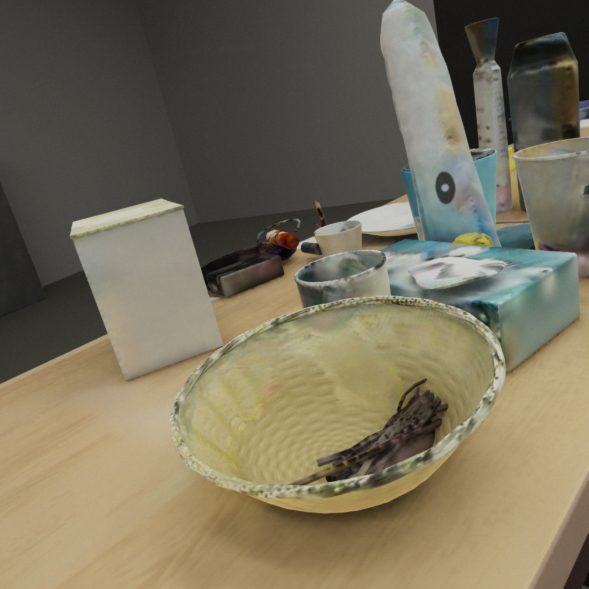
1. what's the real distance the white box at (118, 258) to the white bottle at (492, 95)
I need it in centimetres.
60 cm
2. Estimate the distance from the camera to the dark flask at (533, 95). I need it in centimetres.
71 cm
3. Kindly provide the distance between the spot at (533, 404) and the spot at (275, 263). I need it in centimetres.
47 cm
